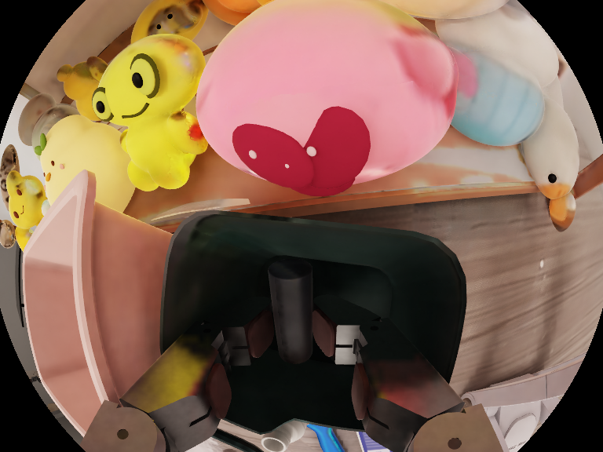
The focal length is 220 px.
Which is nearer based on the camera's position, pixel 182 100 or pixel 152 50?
pixel 152 50

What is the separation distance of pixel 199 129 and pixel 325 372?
25.3 centimetres

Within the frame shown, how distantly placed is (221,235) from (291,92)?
101 mm

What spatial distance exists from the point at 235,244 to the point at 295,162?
0.302ft

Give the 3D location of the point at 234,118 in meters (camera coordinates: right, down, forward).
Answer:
(-0.034, -0.055, 0.097)

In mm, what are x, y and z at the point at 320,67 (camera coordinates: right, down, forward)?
(8, -64, 70)

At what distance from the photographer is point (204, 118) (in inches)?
4.43

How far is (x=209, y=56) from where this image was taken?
26.8 cm

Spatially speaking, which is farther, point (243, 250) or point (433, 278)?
point (243, 250)

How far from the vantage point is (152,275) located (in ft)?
0.43

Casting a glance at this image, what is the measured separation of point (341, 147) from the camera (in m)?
0.09

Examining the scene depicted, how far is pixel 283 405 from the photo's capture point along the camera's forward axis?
111 millimetres

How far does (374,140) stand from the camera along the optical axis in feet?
0.29

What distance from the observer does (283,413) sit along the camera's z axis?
0.330 feet

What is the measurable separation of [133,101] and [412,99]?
8.23 inches

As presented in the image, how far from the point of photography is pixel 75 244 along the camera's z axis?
66mm

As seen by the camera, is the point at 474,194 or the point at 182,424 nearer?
the point at 182,424
